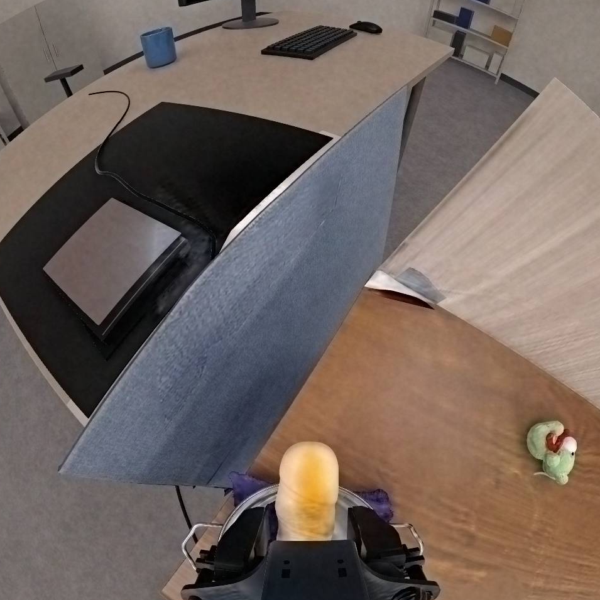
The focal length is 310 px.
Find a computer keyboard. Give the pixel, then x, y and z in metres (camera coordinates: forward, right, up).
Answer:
(305,41), at (0.573, 0.012, 0.632)

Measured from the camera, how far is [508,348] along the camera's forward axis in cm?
24.8

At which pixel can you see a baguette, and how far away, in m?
(301, 508), 0.127 m

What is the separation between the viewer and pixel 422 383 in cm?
23.3

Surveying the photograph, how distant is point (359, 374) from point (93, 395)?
219 mm

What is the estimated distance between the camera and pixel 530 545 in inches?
6.15

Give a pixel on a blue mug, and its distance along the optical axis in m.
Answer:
(164, 46), 0.508 m

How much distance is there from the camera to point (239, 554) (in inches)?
3.75

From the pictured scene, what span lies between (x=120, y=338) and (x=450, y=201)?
0.269 meters

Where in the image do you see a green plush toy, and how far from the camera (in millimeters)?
(555,463), 164 millimeters

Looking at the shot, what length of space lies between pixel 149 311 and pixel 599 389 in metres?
0.438

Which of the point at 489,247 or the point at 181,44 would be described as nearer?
the point at 489,247

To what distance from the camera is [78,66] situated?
0.796 m

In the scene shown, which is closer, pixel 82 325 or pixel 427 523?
pixel 427 523

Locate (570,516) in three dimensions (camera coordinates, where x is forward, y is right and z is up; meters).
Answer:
(0.162, 0.262, -0.207)

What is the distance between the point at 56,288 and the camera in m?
0.234

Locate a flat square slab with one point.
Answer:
[129,245]

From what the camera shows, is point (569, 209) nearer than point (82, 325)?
Yes

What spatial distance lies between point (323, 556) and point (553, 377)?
0.971 feet

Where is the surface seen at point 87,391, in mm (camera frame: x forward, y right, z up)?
(206, -176, -74)

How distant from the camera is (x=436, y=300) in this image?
26.4 centimetres

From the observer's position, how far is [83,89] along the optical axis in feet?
1.776
